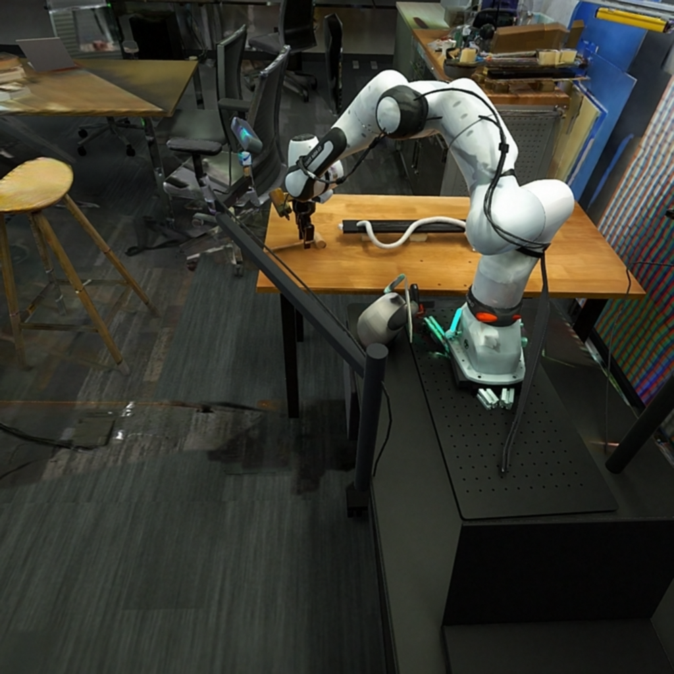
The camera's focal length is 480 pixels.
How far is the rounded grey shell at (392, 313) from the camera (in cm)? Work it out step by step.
Actual span: about 15.1 cm
Endpoints: (357, 328), (416, 304)
Apparent span = sqrt((416 - 357)^2 + (328 - 304)^2) = 64 px
Depth = focal length * actual span / apparent span = 480 * 15.1 / 64 = 113.2 cm
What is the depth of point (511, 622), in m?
0.76
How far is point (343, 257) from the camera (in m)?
1.57
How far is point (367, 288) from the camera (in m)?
1.46
